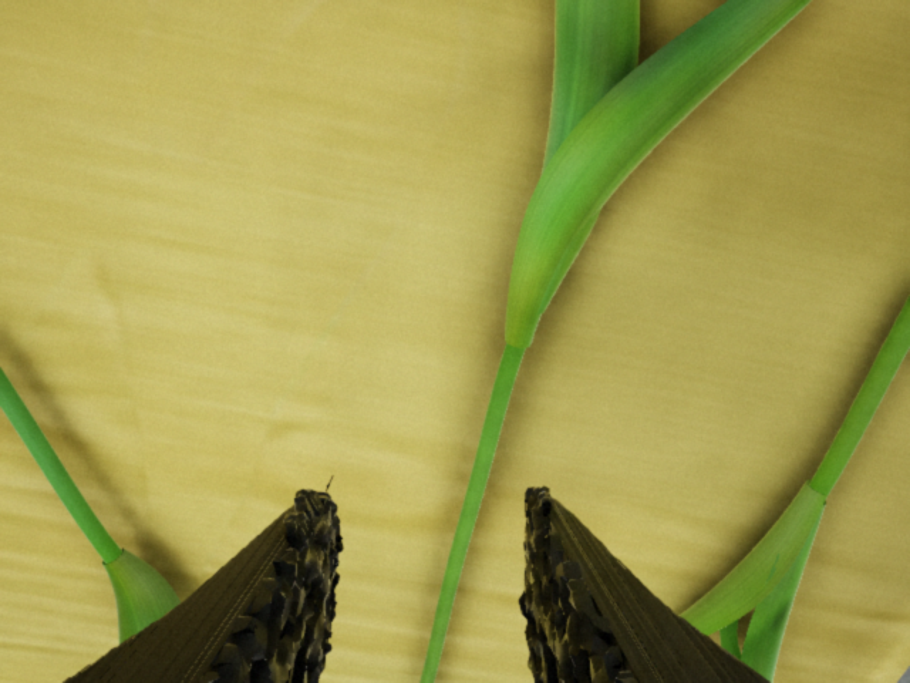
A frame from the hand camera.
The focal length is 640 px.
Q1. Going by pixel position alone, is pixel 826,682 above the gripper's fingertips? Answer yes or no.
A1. No

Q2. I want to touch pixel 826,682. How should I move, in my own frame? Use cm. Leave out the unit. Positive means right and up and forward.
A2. (13.2, -13.4, 6.5)

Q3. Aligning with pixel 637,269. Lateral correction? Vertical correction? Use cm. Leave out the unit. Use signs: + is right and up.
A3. (5.0, 1.4)

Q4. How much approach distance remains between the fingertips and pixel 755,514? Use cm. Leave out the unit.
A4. 6.8

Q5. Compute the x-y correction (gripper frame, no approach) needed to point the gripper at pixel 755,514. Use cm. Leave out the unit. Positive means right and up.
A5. (9.3, -6.1)

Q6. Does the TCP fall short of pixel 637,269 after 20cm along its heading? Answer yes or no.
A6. No

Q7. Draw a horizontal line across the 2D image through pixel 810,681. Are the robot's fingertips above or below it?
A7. Above

